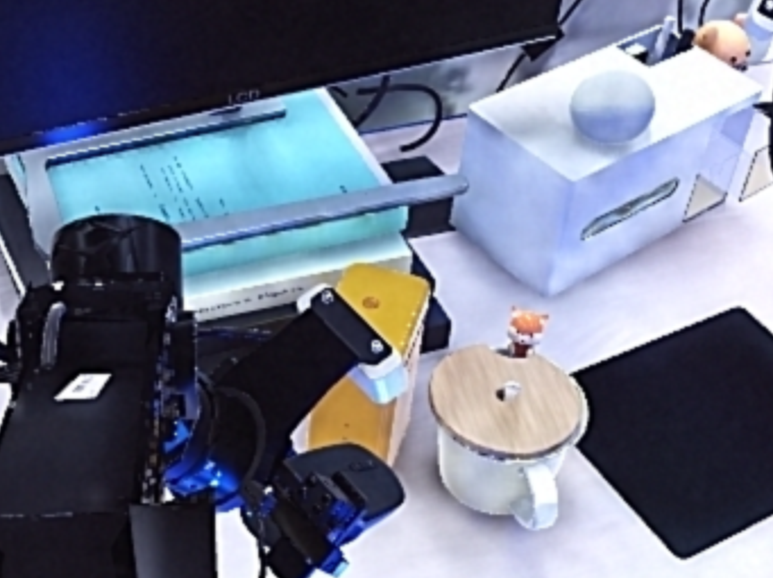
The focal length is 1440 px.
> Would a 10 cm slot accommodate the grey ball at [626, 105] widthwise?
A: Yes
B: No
A
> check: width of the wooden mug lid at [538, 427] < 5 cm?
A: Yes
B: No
B
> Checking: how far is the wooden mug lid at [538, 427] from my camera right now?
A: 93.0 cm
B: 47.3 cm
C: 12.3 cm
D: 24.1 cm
A
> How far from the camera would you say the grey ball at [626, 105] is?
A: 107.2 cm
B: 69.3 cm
A
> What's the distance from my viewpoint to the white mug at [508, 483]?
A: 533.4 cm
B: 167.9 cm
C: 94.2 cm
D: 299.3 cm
C
